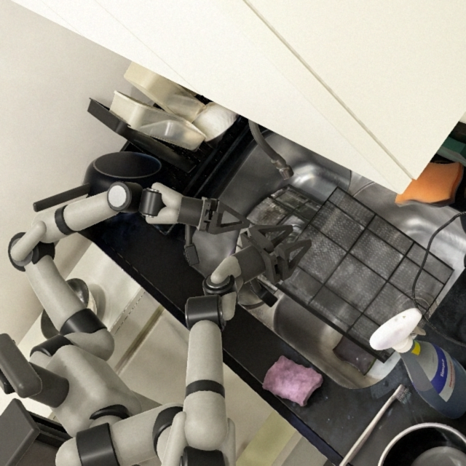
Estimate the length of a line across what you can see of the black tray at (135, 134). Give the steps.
Actual size: about 29.2 cm
Edges: (88, 106), (193, 168)
Size in the image = sqrt((193 - 88)^2 + (168 - 106)^2) = 122 px
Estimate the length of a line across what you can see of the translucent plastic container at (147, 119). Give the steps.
Actual size: about 22.8 cm
Edges: (111, 104), (202, 141)
Size in the image = sqrt((202 - 111)^2 + (141 - 104)^2) = 98 px
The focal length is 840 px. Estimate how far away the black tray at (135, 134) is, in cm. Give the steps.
Distance = focal length * actual size / size in the image = 840 * 29.2 / 122 = 201.0 cm
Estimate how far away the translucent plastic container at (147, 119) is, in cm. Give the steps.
Distance = focal length * actual size / size in the image = 840 * 22.8 / 98 = 195.4 cm
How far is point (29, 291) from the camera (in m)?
2.192
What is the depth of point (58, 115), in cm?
204.5
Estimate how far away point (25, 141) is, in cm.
202.4
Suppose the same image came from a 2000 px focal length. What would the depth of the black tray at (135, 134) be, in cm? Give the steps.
Distance = focal length * actual size / size in the image = 2000 * 29.2 / 122 = 478.7 cm
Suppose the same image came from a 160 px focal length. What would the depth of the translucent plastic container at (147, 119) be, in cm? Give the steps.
Distance = focal length * actual size / size in the image = 160 * 22.8 / 98 = 37.2 cm
